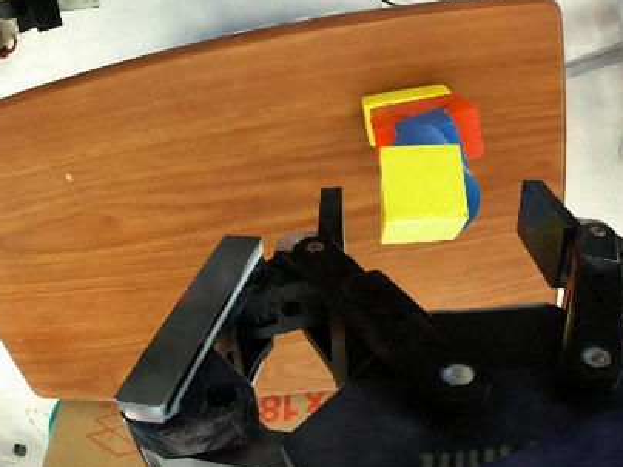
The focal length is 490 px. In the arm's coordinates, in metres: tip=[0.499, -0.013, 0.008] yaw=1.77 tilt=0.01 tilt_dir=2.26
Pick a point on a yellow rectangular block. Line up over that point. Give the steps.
Yellow rectangular block: at (404, 97)
Spot straight below the gripper: (425, 190)
Offset right in the image ≈ 0.013 m, after correcting for the viewing angle (in raw pixels, the point is left of the landing spot)
Offset up in the image ≈ -0.002 m
Image right, in the arm's axes = (cos(yaw), sin(yaw)) = (cos(1.77), sin(1.77)) = (-0.198, 0.980)
Image up, in the arm's axes = (-sin(yaw), cos(yaw)) = (-0.980, -0.198)
Move = offset right · image right + offset up · image up = 0.013 · (-0.198, 0.980) + (-0.002) · (-0.980, -0.198) = (-0.001, 0.013) m
New position = tip + move = (0.499, -0.013) + (-0.001, 0.013) = (0.498, 0.000) m
Distance to move = √((-0.001)² + 0.013²) = 0.013 m
Lined up to begin with (within 0.02 m)? 0.013 < 0.02, so yes
